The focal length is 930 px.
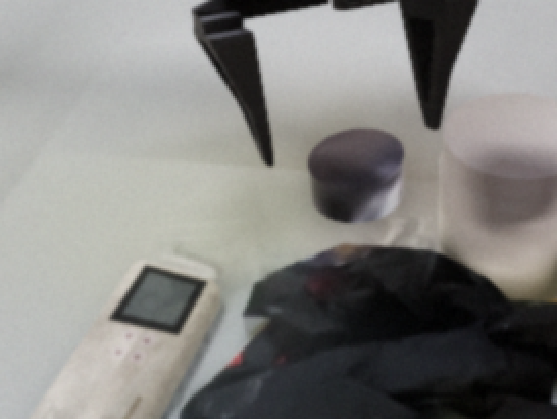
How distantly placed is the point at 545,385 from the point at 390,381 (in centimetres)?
6.6

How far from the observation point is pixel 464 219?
0.420 metres

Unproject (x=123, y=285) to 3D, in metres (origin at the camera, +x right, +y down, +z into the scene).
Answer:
(-0.075, 0.037, 0.454)

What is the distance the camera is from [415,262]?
0.438m

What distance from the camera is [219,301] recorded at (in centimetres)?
46.0

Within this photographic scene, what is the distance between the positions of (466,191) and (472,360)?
7.8cm

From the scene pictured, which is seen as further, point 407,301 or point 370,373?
point 407,301

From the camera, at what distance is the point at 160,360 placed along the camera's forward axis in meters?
0.420

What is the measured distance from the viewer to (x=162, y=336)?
431 millimetres

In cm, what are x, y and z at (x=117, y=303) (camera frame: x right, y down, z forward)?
(-7.6, 4.4, 44.4)

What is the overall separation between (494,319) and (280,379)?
0.320 feet

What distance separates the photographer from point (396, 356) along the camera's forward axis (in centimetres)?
38.8

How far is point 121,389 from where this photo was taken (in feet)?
1.335

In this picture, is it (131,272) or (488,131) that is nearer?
(488,131)

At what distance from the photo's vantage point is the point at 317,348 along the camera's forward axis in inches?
15.76

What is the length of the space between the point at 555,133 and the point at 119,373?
0.223 meters

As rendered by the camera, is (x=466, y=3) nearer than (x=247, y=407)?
No
